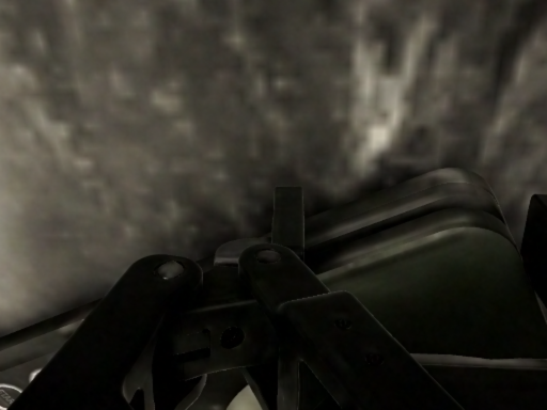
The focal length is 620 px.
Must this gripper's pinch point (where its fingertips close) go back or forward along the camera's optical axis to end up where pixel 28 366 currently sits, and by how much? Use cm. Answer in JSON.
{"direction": "forward", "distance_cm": 4.0}

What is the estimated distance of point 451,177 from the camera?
0.525 ft

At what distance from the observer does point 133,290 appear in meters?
0.106

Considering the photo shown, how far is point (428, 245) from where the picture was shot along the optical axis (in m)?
0.148

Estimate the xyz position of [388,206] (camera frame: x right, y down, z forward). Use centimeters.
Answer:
(3.0, 0.0, 16.2)

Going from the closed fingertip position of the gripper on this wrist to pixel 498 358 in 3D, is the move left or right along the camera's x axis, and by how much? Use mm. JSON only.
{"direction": "right", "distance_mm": 25}

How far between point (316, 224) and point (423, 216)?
0.102 ft

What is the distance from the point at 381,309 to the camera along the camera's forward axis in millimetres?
160

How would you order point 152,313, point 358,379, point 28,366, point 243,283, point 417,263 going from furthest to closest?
point 28,366, point 417,263, point 243,283, point 152,313, point 358,379

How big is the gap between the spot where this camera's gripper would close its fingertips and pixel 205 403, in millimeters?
82

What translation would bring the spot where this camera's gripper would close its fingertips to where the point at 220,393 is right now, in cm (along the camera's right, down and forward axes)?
(-5.2, 5.3, 1.5)

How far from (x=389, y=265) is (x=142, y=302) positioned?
7.0 cm

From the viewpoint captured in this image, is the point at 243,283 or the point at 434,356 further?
the point at 243,283

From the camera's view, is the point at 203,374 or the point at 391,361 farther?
the point at 203,374

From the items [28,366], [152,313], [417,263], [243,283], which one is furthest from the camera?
[28,366]

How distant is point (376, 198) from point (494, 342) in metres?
0.049

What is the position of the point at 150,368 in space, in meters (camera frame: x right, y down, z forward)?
(-0.019, 0.026, 0.097)

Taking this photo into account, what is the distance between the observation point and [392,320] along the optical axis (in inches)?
6.39

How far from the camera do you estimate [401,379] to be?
0.261 ft

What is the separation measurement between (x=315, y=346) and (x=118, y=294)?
0.123ft

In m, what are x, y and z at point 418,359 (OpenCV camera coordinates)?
(0.022, 0.024, 0.096)

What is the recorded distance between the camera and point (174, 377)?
116 mm

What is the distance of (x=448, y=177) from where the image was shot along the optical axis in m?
0.160

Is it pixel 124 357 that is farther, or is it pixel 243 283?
pixel 243 283

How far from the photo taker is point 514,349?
0.166 meters

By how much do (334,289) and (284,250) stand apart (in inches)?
1.65
